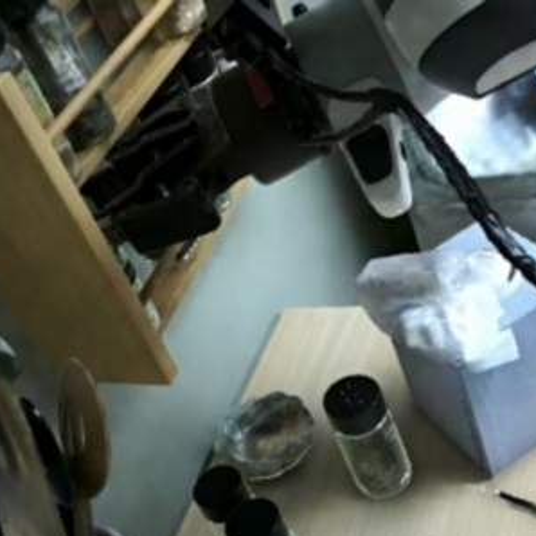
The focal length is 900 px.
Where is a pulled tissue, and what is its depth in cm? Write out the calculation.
Location: (405, 303)
Edges: (374, 322), (499, 304)
Apparent span = sqrt((499 - 374)**2 + (322 - 304)**2) = 126 px
Actual span ~ 9.2 cm
Distance from the camera = focal length * actual span / apparent span = 900 * 9.2 / 126 = 65.7 cm
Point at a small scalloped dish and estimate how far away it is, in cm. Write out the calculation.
Location: (283, 419)
Edges: (221, 460), (309, 411)
Apparent span = sqrt((309 - 221)**2 + (460 - 411)**2) = 101 px
Actual span ~ 8.6 cm
Distance from the camera = focal length * actual span / apparent span = 900 * 8.6 / 101 = 76.6 cm
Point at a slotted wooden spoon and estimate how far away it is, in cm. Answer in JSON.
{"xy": [80, 396], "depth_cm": 50.2}
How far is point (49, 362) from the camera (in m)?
0.628
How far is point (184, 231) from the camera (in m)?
0.519
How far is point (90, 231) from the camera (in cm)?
52.2
